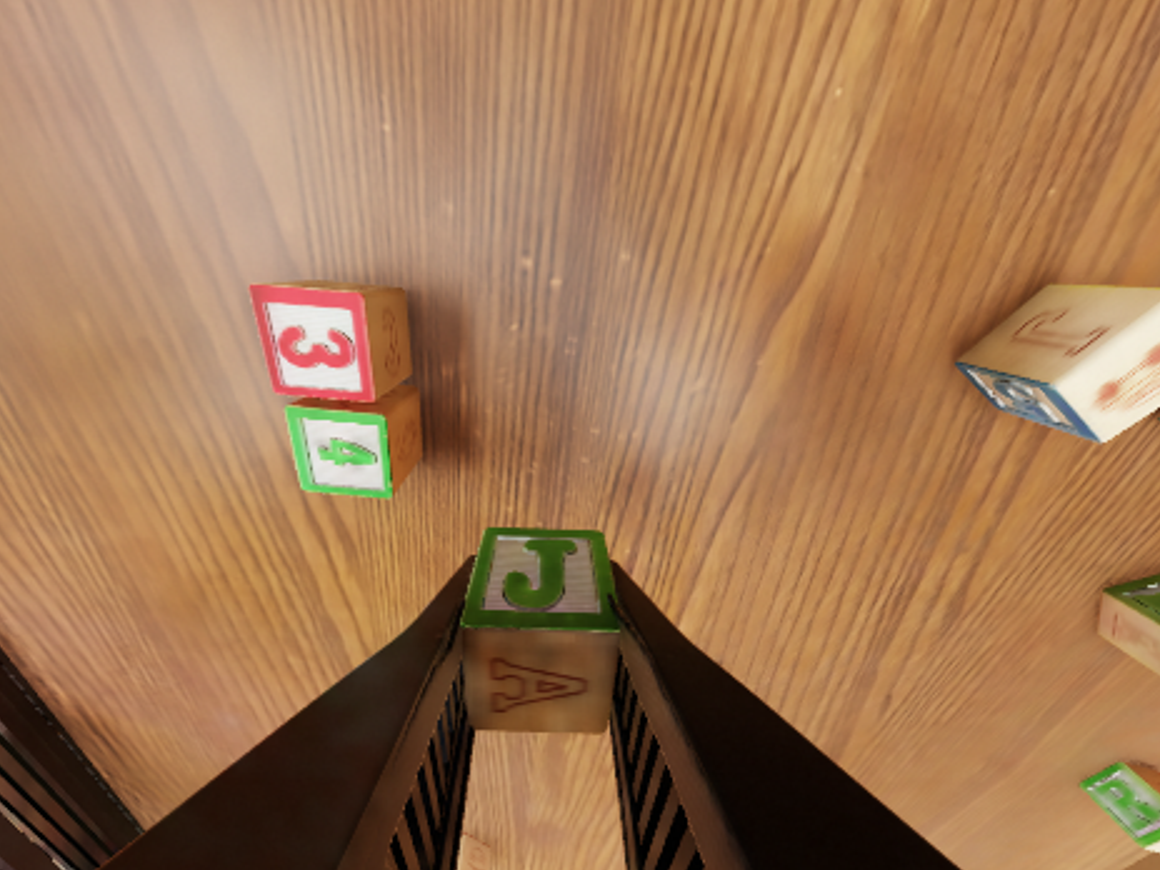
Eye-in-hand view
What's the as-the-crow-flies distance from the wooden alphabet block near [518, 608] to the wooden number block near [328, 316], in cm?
8.7 cm
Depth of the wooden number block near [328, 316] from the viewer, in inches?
3.9 in
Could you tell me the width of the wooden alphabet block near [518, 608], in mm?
28 mm
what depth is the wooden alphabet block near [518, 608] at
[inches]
2.8 in
